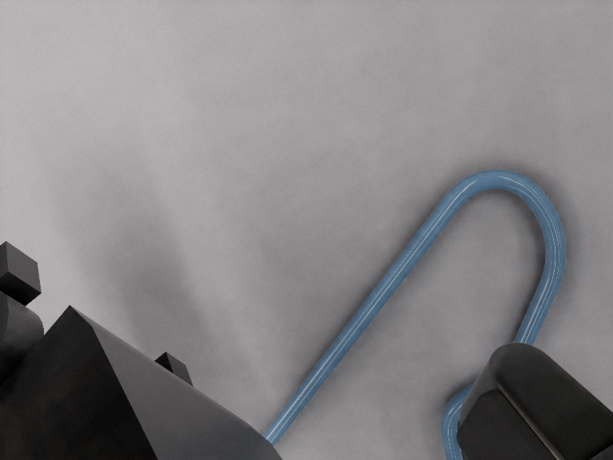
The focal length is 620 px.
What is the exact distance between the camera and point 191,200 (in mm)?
161

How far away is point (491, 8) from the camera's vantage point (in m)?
0.134

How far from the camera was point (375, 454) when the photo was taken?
18.2cm

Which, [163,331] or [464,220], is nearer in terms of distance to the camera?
[464,220]

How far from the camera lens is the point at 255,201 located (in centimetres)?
15.8

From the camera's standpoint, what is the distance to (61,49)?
0.151 meters

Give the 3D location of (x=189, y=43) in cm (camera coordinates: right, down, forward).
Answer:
(-2.8, -4.4, 14.6)

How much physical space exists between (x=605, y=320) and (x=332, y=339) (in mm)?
70

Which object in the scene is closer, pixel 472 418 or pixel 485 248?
pixel 472 418

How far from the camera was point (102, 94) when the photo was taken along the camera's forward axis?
154 millimetres

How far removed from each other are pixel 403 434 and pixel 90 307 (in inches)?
3.81

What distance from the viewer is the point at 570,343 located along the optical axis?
160 mm

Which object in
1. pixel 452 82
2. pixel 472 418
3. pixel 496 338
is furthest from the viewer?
pixel 496 338

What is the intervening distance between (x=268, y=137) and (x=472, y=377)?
0.084 metres

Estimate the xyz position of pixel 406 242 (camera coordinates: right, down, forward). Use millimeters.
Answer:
(25, 3, 156)

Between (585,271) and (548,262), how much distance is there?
1.2cm

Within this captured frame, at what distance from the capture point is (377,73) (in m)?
0.142

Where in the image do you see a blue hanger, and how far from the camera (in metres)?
[535, 314], 0.152 metres
